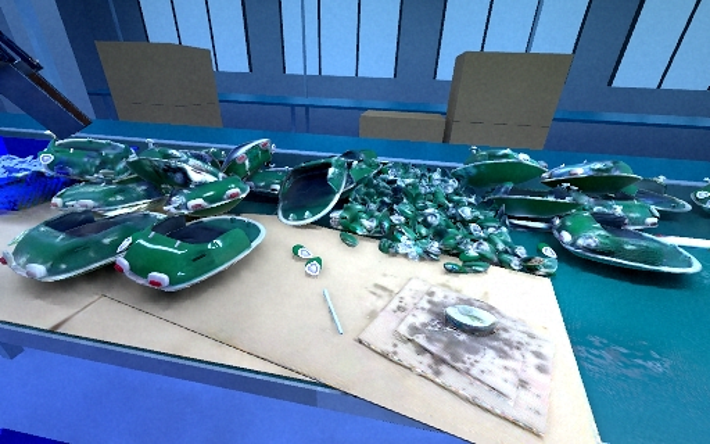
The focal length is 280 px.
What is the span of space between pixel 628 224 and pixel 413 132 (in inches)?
59.34

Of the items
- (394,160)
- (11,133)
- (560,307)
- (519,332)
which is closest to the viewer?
(519,332)

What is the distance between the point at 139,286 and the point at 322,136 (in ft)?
3.644

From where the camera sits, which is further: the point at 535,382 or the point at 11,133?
the point at 11,133

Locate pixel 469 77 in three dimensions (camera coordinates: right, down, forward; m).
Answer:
(0.668, -0.846, 1.658)

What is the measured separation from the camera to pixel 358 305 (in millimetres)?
339

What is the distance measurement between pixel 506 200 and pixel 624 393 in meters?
0.335

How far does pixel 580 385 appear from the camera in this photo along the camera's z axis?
0.845ft

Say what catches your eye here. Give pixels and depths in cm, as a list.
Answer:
- large tan cardboard sheet [284, 311]: 32.6 cm
- stained cardboard square [531, 365]: 27.1 cm
- green housing [175, 264]: 32.0 cm

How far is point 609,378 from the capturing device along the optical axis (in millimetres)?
270

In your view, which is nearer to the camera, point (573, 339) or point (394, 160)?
point (573, 339)

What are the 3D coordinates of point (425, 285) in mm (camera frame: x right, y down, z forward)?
(92, 83, 373)

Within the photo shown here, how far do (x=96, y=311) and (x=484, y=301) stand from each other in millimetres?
451

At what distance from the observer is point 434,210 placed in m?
0.493

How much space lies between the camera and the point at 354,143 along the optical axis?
1.227m

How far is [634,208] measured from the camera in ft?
1.714

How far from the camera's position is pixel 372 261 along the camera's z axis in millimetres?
424

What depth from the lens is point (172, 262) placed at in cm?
32.1
